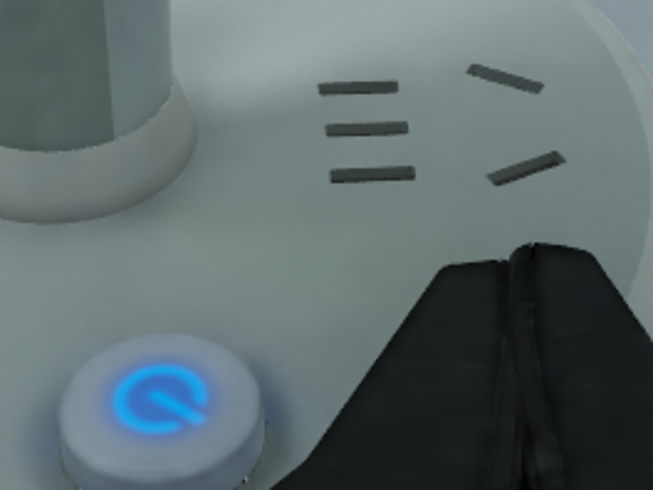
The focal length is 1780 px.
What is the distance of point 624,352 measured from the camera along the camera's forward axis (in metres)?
0.088

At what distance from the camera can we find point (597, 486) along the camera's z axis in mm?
71

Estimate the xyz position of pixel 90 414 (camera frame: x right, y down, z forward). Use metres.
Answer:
(-0.018, 0.013, 0.137)

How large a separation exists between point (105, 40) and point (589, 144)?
47mm

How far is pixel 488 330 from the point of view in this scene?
0.307 feet

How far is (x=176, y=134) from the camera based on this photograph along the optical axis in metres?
0.164

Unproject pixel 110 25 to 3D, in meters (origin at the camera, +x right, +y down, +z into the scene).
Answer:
(-0.018, -0.018, 0.150)

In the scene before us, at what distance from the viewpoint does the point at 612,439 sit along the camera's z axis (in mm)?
77

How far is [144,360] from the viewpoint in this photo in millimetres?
141

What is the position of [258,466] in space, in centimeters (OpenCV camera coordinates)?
(-0.5, 1.7, 13.9)

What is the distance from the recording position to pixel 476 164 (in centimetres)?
16.6

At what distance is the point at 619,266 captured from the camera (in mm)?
155

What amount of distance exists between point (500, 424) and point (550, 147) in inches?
3.59

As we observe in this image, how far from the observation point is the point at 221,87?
0.175 meters
